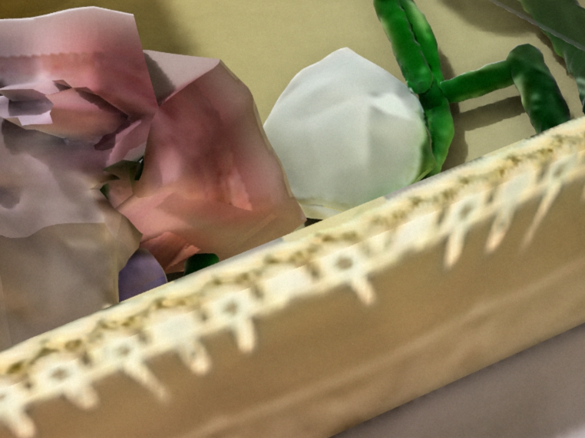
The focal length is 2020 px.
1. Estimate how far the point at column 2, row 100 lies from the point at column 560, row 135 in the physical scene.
126 millimeters
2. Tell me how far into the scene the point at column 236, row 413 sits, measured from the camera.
445 millimeters
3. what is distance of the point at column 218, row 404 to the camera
440 millimeters
